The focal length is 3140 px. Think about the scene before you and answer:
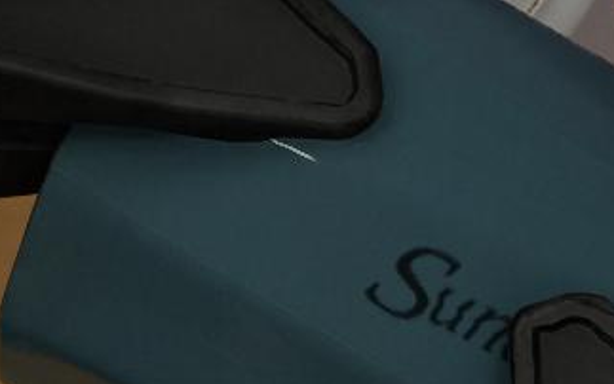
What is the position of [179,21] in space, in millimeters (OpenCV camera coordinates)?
(-17, -22, 415)

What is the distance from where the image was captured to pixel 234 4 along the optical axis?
41.6cm

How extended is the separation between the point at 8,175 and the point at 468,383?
0.232ft

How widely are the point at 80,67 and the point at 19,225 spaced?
428 mm

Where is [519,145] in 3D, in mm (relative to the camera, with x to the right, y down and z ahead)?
(28, -6, 414)

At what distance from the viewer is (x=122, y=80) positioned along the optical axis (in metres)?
0.404

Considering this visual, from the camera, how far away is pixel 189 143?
16.29 inches

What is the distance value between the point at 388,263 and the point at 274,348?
1.9cm

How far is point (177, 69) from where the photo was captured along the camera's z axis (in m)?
0.412

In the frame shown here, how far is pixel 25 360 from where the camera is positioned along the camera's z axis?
43.4 cm

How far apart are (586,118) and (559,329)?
0.032 m

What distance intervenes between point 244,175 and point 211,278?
0.046 feet

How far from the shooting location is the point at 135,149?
415 millimetres

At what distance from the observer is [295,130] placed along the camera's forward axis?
40.9 cm

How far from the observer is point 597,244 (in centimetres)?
40.8

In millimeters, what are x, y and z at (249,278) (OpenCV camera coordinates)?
(-7, 11, 412)

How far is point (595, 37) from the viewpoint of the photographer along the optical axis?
559 millimetres
